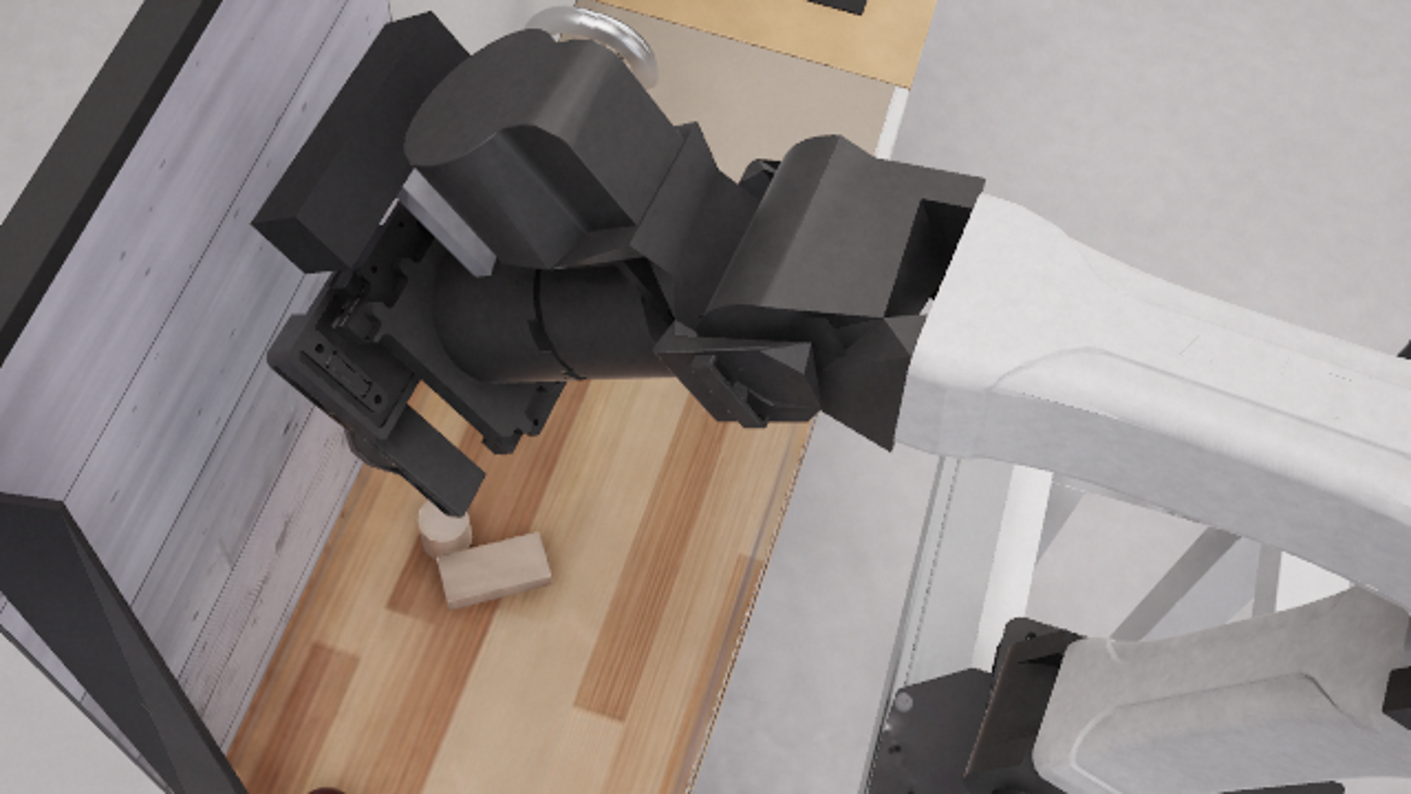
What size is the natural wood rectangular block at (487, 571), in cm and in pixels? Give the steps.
Real size ≈ 5.9 cm
Edge pixels: (443, 583), (546, 557)
Size in pixels = √((546 − 443)² + (583 − 557)²) = 106 px
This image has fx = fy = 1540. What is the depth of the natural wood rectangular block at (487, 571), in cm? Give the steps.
Distance = focal length × real size ÷ size in pixels = 1540 × 5.9 ÷ 106 = 85.7 cm
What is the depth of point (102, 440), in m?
0.567
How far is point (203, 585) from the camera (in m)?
0.710
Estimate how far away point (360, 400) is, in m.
0.545
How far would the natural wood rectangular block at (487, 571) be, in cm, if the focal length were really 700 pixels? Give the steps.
Distance = focal length × real size ÷ size in pixels = 700 × 5.9 ÷ 106 = 39.0 cm
